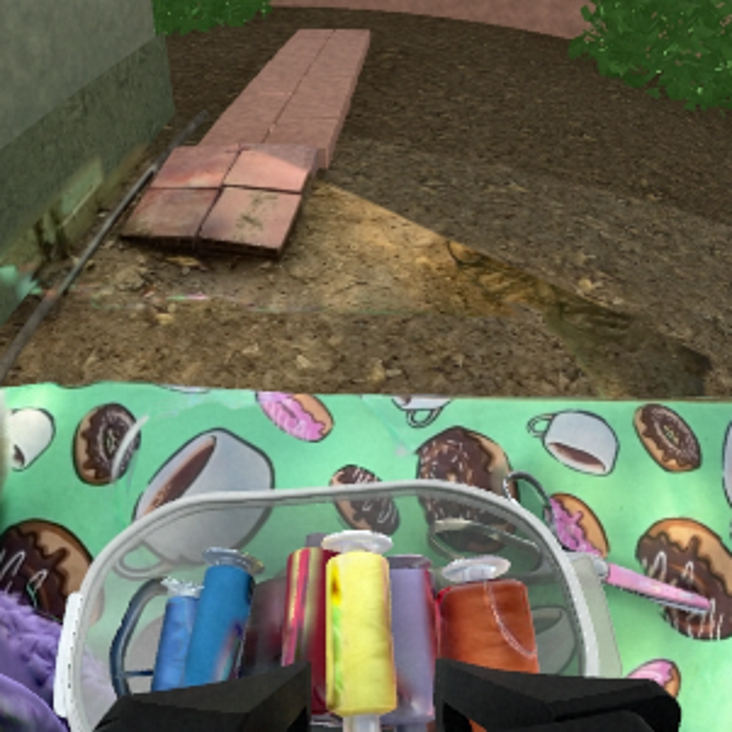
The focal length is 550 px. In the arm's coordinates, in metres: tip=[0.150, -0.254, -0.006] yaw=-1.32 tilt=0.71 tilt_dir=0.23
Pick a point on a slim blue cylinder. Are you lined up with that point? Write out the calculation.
Slim blue cylinder: pixel (178, 618)
Going straight down, the gripper lands at: (370, 689)
Gap right in the picture ≈ -0.064 m
Gap up in the picture ≈ 0.026 m
Picture right, in the arm's axes = (cos(yaw), sin(yaw)) = (cos(-1.32), sin(-1.32)) = (0.248, -0.969)
Picture up, in the arm's axes = (-sin(yaw), cos(yaw)) = (0.969, 0.248)
Move = gap right × picture right + gap up × picture up = -0.064 × (0.248, -0.969) + 0.026 × (0.969, 0.248) = (0.009, 0.068) m
Target = tip + move = (0.150, -0.254) + (0.009, 0.068) = (0.159, -0.186) m
Distance to move = √(0.009² + 0.068²) = 0.069 m
Lined up (within 0.02 m)? 0.069 ≥ 0.02, so no
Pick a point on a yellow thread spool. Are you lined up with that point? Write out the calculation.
Yellow thread spool: pixel (370, 648)
Going straight down, the gripper lands at: (370, 689)
Gap right in the picture ≈ 0.000 m
Gap up in the picture ≈ 0.012 m
Picture right, in the arm's axes = (cos(yaw), sin(yaw)) = (cos(-1.32), sin(-1.32)) = (0.248, -0.969)
Picture up, in the arm's axes = (-sin(yaw), cos(yaw)) = (0.969, 0.248)
Move = gap right × picture right + gap up × picture up = 0.000 × (0.248, -0.969) + 0.012 × (0.969, 0.248) = (0.012, 0.003) m
Target = tip + move = (0.150, -0.254) + (0.012, 0.003) = (0.162, -0.251) m
Distance to move = √(0.012² + 0.003²) = 0.012 m
Lined up (within 0.02 m)? 0.012 < 0.02, so yes
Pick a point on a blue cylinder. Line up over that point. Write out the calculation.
Blue cylinder: pixel (200, 667)
Going straight down, the gripper lands at: (370, 689)
Gap right in the picture ≈ -0.052 m
Gap up in the picture ≈ 0.008 m
Picture right, in the arm's axes = (cos(yaw), sin(yaw)) = (cos(-1.32), sin(-1.32)) = (0.248, -0.969)
Picture up, in the arm's axes = (-sin(yaw), cos(yaw)) = (0.969, 0.248)
Move = gap right × picture right + gap up × picture up = -0.052 × (0.248, -0.969) + 0.008 × (0.969, 0.248) = (-0.005, 0.052) m
Target = tip + move = (0.150, -0.254) + (-0.005, 0.052) = (0.145, -0.202) m
Distance to move = √((-0.005)² + 0.052²) = 0.052 m
Lined up already (within 0.02 m)? 0.052 ≥ 0.02, so no
